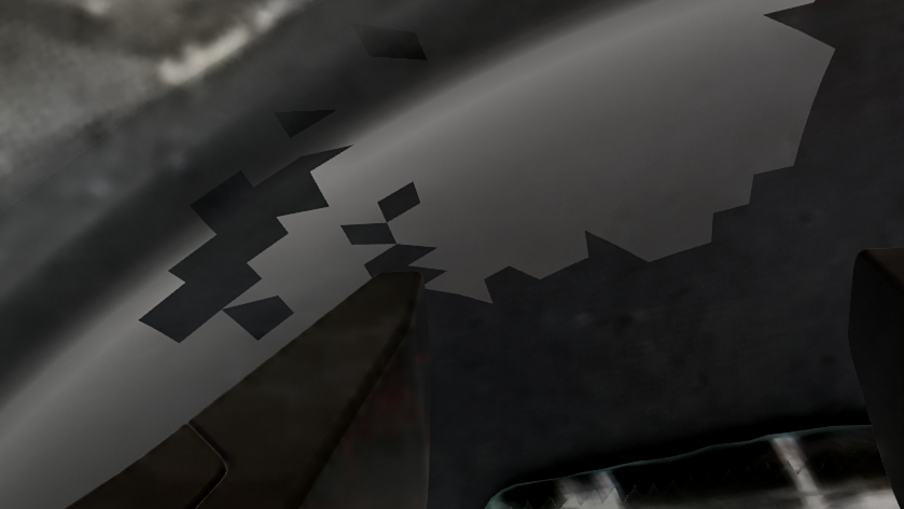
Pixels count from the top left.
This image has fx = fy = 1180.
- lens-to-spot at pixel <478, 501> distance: 244mm
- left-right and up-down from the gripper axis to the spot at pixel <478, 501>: 17mm left, 101mm down
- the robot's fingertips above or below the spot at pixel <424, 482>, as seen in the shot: above
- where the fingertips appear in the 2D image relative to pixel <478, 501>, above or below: above
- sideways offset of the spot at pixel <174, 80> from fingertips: 49mm left
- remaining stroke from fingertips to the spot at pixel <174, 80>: 30mm
